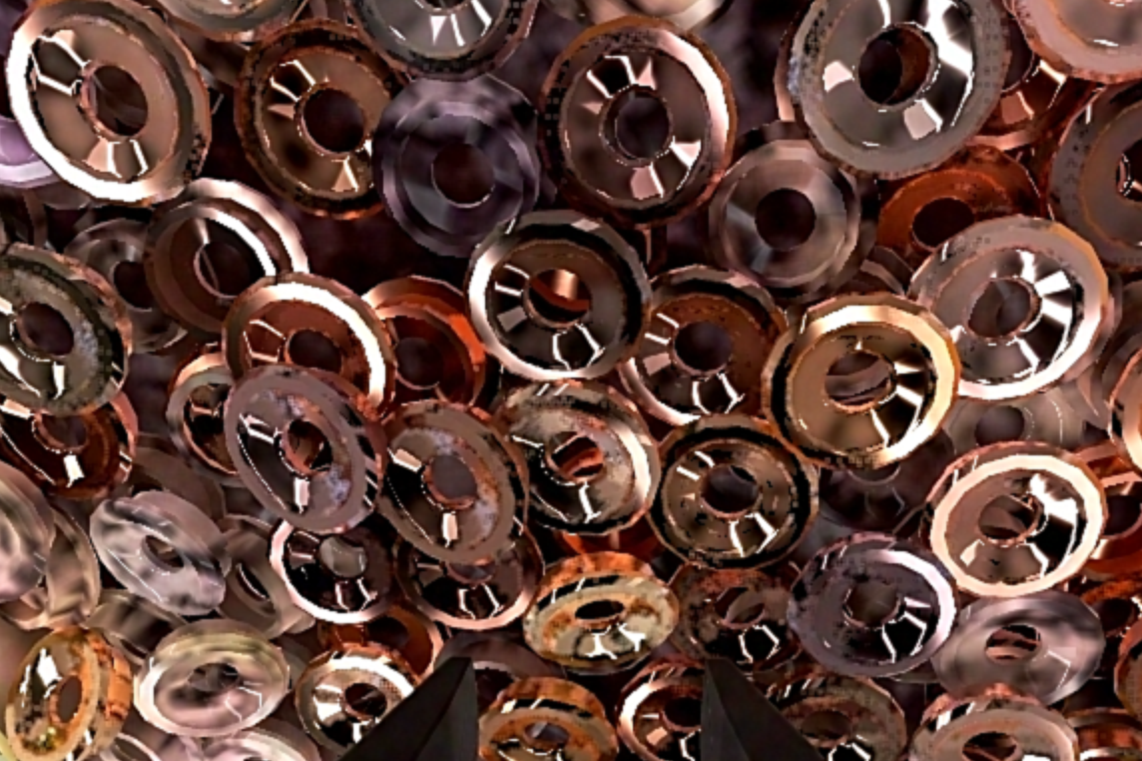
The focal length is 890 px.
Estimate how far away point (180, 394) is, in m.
0.12
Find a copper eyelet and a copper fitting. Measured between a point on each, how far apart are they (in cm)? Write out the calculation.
Copper eyelet: pixel (579, 578), depth ~ 11.2 cm
Copper fitting: pixel (318, 506), depth ~ 10.5 cm
Gap in the image plane ~ 3.2 cm
Depth gap = 11.2 - 10.5 = 0.7 cm
Straight-line distance = sqrt(gap in the image plane**2 + depth gap**2) = sqrt(3.2**2 + 0.7**2) = 3.3 cm
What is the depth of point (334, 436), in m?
0.10
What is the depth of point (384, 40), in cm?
9.4
